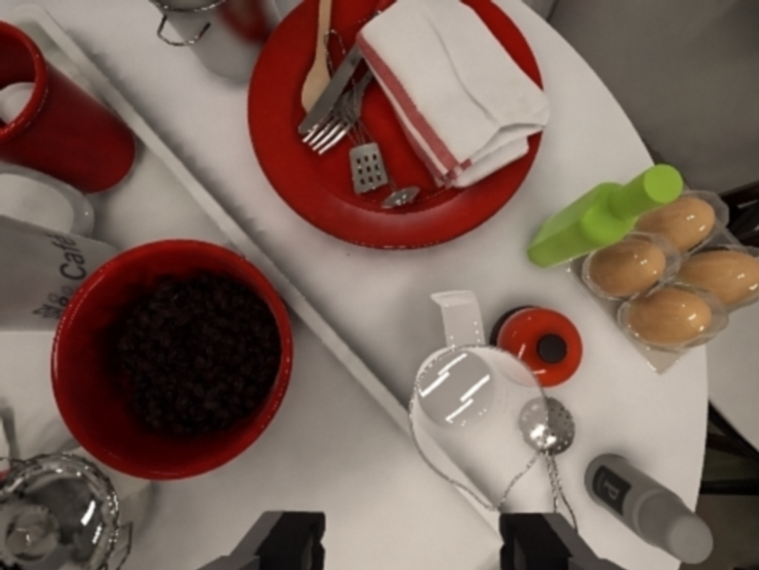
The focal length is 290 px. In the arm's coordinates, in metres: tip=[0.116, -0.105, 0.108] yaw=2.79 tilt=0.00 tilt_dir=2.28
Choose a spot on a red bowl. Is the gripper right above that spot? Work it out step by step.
Red bowl: at (100, 394)
Going straight down, the gripper lands at: (409, 422)
Gap right in the picture ≈ -0.224 m
Gap up in the picture ≈ 0.005 m
Picture right, in the arm's axes = (cos(yaw), sin(yaw)) = (cos(2.79), sin(2.79)) = (-0.939, 0.344)
Picture up, in the arm's axes = (-sin(yaw), cos(yaw)) = (-0.344, -0.939)
Move = gap right × picture right + gap up × picture up = -0.224 × (-0.939, 0.344) + 0.005 × (-0.344, -0.939) = (0.209, -0.082) m
New position = tip + move = (0.116, -0.105) + (0.209, -0.082) = (0.325, -0.187) m
Distance to move = √(0.209² + (-0.082)²) = 0.225 m
Lined up (within 0.02 m)? 0.225 ≥ 0.02, so no
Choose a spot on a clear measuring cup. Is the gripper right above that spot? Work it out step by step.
Clear measuring cup: at (481, 412)
Going straight down, the gripper lands at: (409, 422)
Gap right in the picture ≈ 0.064 m
Gap up in the picture ≈ -0.017 m, ignoring height (the point only appears above the landing spot because of the viewpoint)
Picture right, in the arm's axes = (cos(yaw), sin(yaw)) = (cos(2.79), sin(2.79)) = (-0.939, 0.344)
Picture up, in the arm's axes = (-sin(yaw), cos(yaw)) = (-0.344, -0.939)
Move = gap right × picture right + gap up × picture up = 0.064 × (-0.939, 0.344) + (-0.017) × (-0.344, -0.939) = (-0.054, 0.038) m
New position = tip + move = (0.116, -0.105) + (-0.054, 0.038) = (0.062, -0.067) m
Distance to move = √((-0.054)² + 0.038²) = 0.066 m
Lined up (within 0.02 m)? 0.066 ≥ 0.02, so no
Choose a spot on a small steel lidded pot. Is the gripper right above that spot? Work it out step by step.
Small steel lidded pot: at (126, 518)
Going straight down, the gripper lands at: (409, 422)
Gap right in the picture ≈ -0.210 m
Gap up in the picture ≈ -0.088 m
Picture right, in the arm's axes = (cos(yaw), sin(yaw)) = (cos(2.79), sin(2.79)) = (-0.939, 0.344)
Picture up, in the arm's axes = (-sin(yaw), cos(yaw)) = (-0.344, -0.939)
Move = gap right × picture right + gap up × picture up = -0.210 × (-0.939, 0.344) + (-0.088) × (-0.344, -0.939) = (0.227, 0.010) m
New position = tip + move = (0.116, -0.105) + (0.227, 0.010) = (0.343, -0.095) m
Distance to move = √(0.227² + 0.010²) = 0.227 m
Lined up (within 0.02 m)? 0.227 ≥ 0.02, so no
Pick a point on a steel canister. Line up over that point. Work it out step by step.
Steel canister: at (226, 29)
Going straight down, the gripper lands at: (409, 422)
Gap right in the picture ≈ -0.146 m
Gap up in the picture ≈ 0.291 m
Picture right, in the arm's axes = (cos(yaw), sin(yaw)) = (cos(2.79), sin(2.79)) = (-0.939, 0.344)
Picture up, in the arm's axes = (-sin(yaw), cos(yaw)) = (-0.344, -0.939)
Move = gap right × picture right + gap up × picture up = -0.146 × (-0.939, 0.344) + 0.291 × (-0.344, -0.939) = (0.037, -0.323) m
New position = tip + move = (0.116, -0.105) + (0.037, -0.323) = (0.153, -0.428) m
Distance to move = √(0.037² + (-0.323)²) = 0.325 m
Lined up before the move (within 0.02 m)? 0.325 ≥ 0.02, so no
